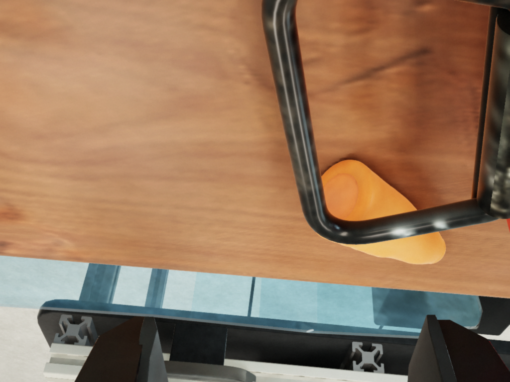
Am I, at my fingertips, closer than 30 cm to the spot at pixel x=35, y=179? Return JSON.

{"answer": true}

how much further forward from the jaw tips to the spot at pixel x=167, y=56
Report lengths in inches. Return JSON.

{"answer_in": 3.8}

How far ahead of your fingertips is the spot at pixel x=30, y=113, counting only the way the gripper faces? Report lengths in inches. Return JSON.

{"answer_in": 4.0}

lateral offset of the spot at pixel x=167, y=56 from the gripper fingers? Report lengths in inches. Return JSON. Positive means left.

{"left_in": 1.4}

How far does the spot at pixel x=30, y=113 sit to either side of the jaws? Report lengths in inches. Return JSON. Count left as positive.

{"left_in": 3.5}

